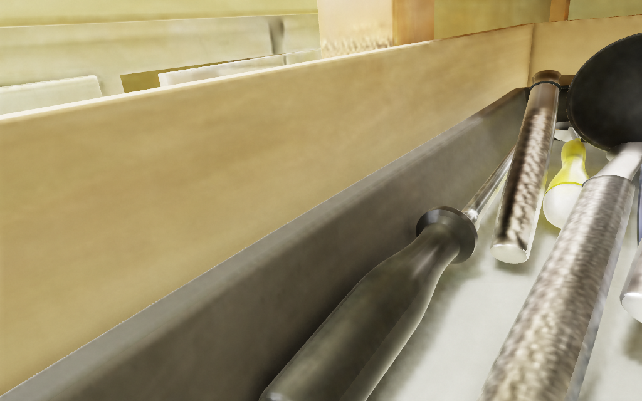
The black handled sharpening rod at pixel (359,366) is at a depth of 103 millimeters.
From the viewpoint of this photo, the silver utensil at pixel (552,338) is 101 millimeters away.
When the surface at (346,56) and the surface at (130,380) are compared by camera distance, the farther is the surface at (346,56).
